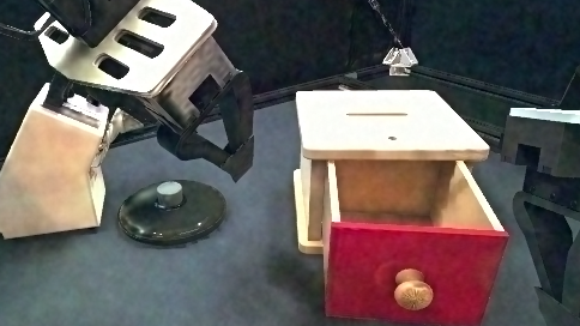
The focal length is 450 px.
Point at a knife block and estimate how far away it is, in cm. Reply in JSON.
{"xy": [54, 199], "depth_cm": 42.9}
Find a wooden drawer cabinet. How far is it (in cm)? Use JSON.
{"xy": [427, 237], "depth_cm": 29.0}
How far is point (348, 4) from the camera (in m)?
0.810
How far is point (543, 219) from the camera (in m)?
0.216
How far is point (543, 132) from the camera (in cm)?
18.7
